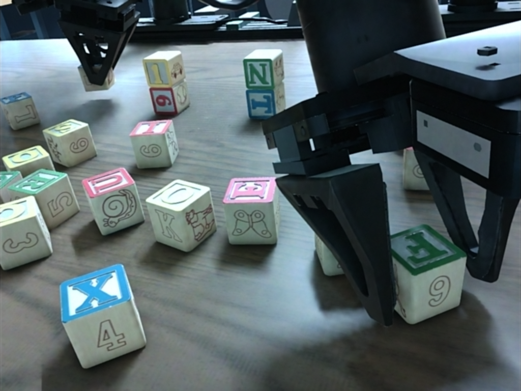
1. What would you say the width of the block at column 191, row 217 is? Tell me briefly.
Approximately 3.9 cm.
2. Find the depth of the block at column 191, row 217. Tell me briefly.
It's 27.4 cm away.
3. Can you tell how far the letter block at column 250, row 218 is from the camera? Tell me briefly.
It's 27.0 cm away.
